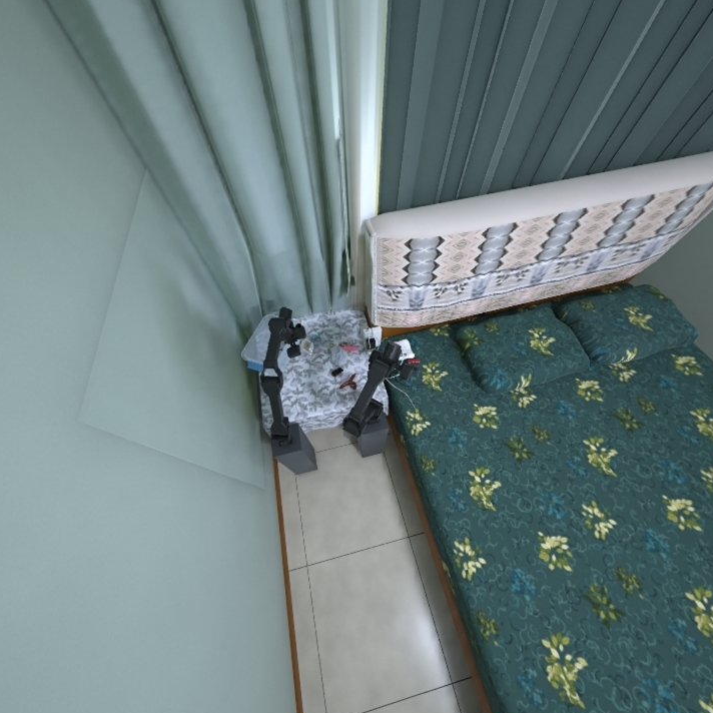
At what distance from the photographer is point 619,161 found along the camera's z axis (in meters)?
1.45

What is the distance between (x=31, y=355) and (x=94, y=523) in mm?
313

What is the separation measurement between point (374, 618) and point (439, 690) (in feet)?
1.26

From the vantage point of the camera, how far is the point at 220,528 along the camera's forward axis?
3.052 feet

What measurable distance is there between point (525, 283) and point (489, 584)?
142.1 centimetres

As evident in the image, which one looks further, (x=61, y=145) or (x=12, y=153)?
(x=61, y=145)

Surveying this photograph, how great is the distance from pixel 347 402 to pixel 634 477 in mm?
1366

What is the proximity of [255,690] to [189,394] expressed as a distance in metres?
1.02

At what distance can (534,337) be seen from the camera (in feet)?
5.21

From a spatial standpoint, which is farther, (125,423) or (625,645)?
(625,645)

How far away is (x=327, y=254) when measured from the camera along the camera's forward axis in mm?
1400

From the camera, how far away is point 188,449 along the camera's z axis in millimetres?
842

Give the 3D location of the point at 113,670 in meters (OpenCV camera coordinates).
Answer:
(-0.419, 0.538, 0.462)

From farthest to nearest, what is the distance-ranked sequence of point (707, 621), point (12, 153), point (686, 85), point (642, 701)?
point (686, 85), point (707, 621), point (642, 701), point (12, 153)

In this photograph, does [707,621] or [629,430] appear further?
[629,430]

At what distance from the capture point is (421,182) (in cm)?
128.1

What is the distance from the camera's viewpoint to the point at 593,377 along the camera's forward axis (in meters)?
1.59

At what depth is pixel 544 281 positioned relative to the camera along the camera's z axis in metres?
1.58

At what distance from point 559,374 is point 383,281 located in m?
1.05

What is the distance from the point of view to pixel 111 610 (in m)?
0.48

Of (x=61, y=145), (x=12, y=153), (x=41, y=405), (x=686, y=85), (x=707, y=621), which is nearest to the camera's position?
(x=41, y=405)

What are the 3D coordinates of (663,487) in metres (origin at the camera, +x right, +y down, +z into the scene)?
(1.376, 0.586, 1.307)

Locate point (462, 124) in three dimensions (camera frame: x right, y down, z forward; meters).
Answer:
(0.409, -0.911, 1.121)
